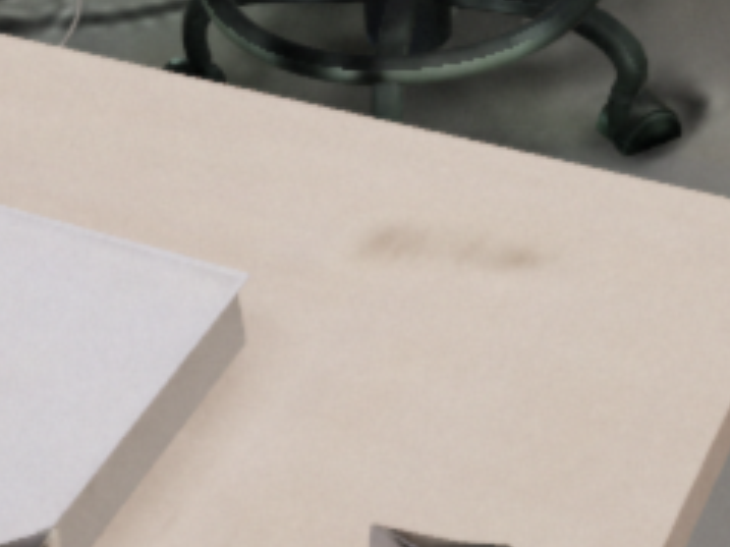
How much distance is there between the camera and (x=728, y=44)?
1530 millimetres

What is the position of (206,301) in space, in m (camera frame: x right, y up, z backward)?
(-0.036, -0.006, -0.400)

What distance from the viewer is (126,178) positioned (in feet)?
1.536

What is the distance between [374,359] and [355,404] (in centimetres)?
1.5

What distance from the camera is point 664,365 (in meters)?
0.402

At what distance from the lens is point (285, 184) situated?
1.512ft

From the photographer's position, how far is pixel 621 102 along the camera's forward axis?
1.409 metres

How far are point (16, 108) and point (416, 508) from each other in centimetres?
19.0

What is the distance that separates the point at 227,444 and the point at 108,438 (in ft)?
0.109

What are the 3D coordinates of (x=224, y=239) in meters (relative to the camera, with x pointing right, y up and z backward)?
(-0.036, 0.009, -0.446)

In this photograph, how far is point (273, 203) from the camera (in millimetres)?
456

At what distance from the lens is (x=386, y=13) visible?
142.7cm

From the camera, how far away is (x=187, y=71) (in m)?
1.503

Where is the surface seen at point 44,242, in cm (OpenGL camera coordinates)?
(-7.7, 0.7, -42.0)

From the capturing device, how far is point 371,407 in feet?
1.309
